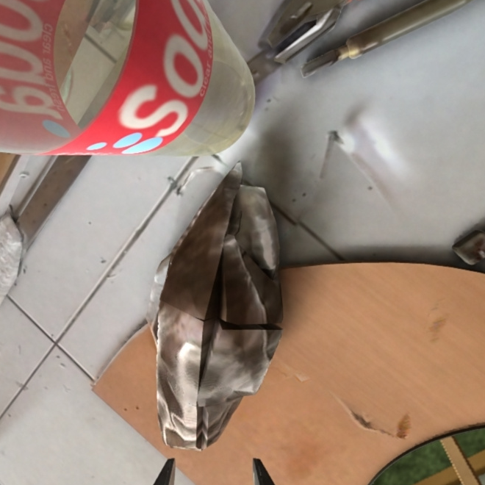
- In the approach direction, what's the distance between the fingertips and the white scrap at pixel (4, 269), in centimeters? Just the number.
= 23.5
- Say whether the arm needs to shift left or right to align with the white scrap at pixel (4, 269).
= left
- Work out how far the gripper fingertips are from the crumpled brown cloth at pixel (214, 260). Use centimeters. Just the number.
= 12.6
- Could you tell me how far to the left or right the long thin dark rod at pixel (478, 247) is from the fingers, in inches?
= 7.5 right
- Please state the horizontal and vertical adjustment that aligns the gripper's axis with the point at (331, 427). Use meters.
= 0.110 right, 0.102 down
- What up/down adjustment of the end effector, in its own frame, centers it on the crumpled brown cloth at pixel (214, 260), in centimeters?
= 6.1 up
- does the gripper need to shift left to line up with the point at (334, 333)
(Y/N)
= N
